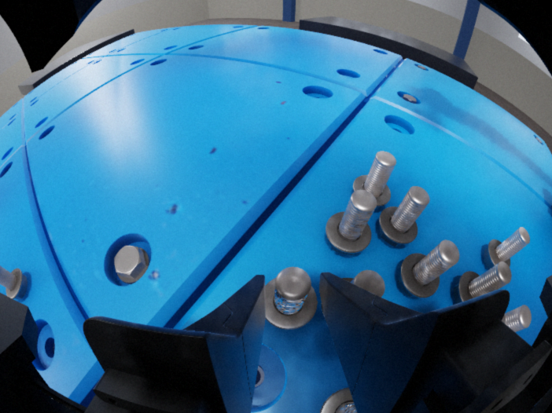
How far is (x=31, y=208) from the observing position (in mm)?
178

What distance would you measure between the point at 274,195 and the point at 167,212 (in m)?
0.09

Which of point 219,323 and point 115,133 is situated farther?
point 115,133

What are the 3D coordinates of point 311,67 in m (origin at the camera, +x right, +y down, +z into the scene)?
(0.067, -0.258, 0.379)

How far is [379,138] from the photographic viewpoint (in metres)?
0.24

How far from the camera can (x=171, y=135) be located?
0.24 m

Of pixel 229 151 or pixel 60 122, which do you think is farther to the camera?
pixel 60 122

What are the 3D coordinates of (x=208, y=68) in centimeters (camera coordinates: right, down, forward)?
(-12.8, -26.6, 38.2)

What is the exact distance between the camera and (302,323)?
117mm

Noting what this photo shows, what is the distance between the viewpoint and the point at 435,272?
0.11m

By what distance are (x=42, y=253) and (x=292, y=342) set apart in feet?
0.80

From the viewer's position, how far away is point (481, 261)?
148 mm

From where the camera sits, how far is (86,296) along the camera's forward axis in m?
0.13

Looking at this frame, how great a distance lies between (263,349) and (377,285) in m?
0.09

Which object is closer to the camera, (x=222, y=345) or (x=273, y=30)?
(x=222, y=345)

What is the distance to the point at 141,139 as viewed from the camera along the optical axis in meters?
0.24

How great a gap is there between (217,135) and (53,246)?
0.21m
